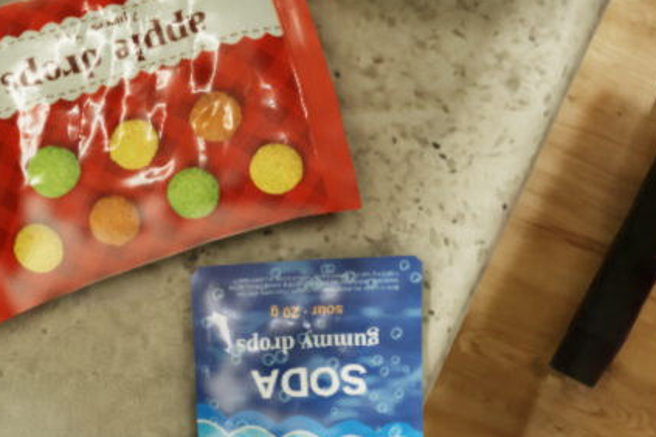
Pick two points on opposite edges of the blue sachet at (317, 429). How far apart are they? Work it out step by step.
Real span ≈ 7.9 cm
Edge pixels: (198, 434), (423, 425)
Span in the image = sqrt((423 - 198)^2 + (434 - 425)^2) = 225 px
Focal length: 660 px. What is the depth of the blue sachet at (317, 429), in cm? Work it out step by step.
Depth = focal length * real span / span in the image = 660 * 7.9 / 225 = 23.2 cm
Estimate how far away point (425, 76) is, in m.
0.234
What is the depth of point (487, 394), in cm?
111.2
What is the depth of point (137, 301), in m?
0.236
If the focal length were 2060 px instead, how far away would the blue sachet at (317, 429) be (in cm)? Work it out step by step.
Depth = focal length * real span / span in the image = 2060 * 7.9 / 225 = 72.3 cm
